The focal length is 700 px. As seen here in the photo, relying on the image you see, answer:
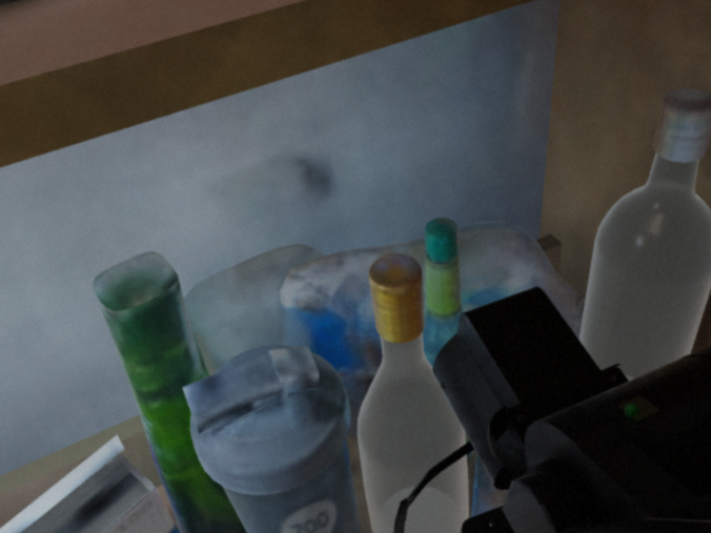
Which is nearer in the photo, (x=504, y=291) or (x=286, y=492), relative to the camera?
(x=286, y=492)

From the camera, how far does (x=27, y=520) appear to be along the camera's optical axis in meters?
0.413

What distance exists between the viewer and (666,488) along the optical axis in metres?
0.170

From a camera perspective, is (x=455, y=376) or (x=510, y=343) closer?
(x=510, y=343)

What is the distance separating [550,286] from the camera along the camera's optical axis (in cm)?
52.9

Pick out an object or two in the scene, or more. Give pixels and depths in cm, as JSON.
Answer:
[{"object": "grey shaker bottle", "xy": [282, 413], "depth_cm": 39.8}]

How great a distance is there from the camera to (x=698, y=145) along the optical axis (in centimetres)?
42.0

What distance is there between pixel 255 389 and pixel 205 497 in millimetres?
156

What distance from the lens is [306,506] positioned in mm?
426

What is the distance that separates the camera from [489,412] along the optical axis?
0.942 ft

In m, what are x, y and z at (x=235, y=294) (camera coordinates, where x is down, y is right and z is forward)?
(0.020, -0.085, 0.496)

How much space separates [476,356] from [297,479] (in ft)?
0.519

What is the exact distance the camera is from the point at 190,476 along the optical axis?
19.43 inches

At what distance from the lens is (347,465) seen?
1.486 feet

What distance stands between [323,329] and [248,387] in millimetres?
131

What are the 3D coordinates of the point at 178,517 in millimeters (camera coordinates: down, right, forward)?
(185, -131, 520)

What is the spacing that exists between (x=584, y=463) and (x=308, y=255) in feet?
1.137

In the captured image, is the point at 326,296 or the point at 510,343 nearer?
the point at 510,343
